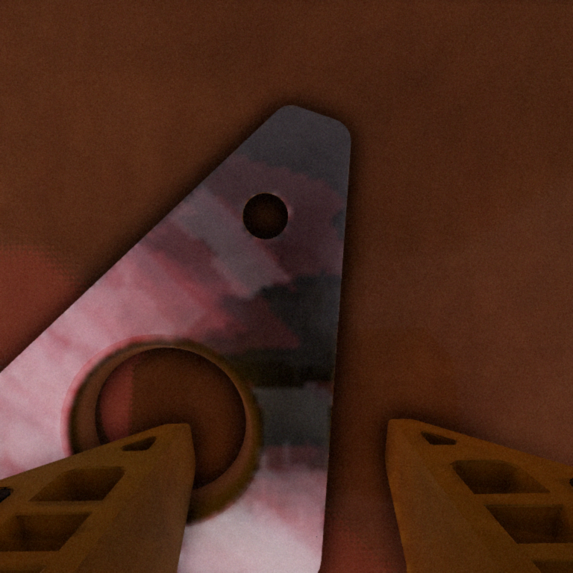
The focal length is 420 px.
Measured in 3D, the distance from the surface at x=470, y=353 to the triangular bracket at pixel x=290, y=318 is 0.042 metres.
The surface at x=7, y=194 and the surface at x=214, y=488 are 0.080 metres apart.
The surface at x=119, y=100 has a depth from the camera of 0.089 metres.
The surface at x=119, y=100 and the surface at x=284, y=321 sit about 0.058 metres from each other.
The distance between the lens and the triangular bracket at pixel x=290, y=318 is 0.087 metres.
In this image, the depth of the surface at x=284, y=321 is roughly 0.087 metres.
